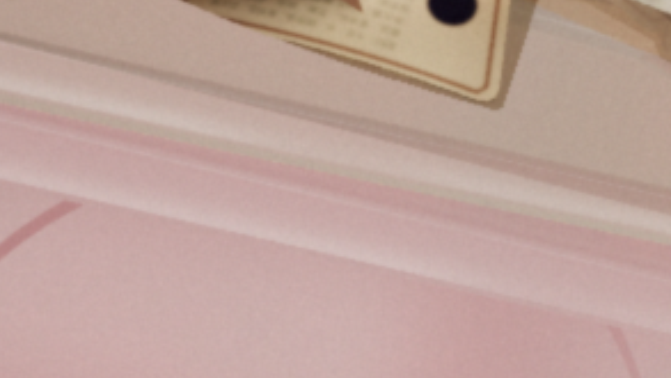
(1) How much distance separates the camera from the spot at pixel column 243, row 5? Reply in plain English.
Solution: 222 millimetres.
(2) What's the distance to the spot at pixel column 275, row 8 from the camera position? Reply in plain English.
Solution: Estimated at 222 millimetres.
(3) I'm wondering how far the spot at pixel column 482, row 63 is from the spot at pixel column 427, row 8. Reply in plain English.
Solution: Around 16 millimetres.
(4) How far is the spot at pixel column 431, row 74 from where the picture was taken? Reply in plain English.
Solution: Estimated at 216 millimetres.
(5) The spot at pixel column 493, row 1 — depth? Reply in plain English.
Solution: Depth: 227 millimetres.
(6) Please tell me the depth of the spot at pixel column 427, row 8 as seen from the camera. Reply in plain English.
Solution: Around 224 millimetres.
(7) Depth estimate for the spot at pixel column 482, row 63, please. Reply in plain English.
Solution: It's roughly 220 millimetres from the lens.
